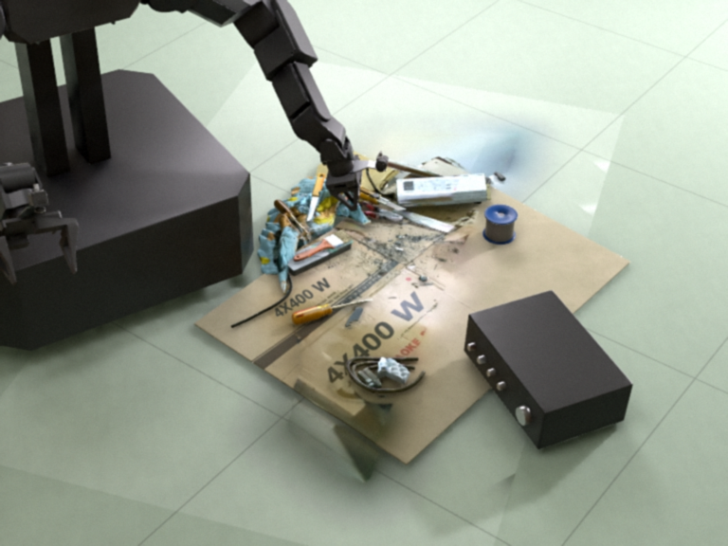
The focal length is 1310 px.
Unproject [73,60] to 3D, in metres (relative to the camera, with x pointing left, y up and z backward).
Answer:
(0.589, 0.431, -2.662)

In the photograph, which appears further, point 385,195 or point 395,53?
point 395,53

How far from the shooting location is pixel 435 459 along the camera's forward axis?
250.3 cm

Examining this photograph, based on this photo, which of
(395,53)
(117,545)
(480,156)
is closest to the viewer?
(117,545)

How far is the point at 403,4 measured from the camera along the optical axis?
3.94 meters

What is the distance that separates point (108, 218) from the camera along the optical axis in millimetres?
2665

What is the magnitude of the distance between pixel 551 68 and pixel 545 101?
0.588ft

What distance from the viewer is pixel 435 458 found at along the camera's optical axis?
2.50m

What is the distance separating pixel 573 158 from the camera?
330.8 cm

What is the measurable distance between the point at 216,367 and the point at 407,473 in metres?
0.48

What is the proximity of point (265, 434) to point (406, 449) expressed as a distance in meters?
0.27

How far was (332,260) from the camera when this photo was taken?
2.96 meters

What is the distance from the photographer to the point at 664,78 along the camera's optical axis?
362.5 cm

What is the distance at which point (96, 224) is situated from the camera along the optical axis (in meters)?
2.65

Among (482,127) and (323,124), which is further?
(482,127)

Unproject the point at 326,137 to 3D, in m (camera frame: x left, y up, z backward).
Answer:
(0.079, 0.285, -2.776)

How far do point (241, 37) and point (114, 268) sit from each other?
51.20 inches
